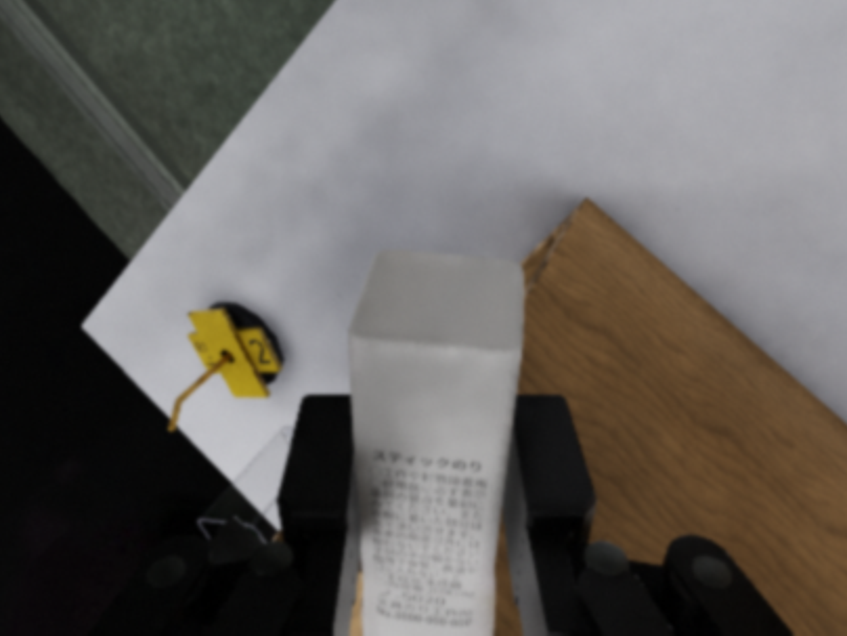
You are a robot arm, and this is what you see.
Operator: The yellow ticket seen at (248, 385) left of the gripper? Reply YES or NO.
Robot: YES
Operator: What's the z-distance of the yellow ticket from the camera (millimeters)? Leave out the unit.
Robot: 489
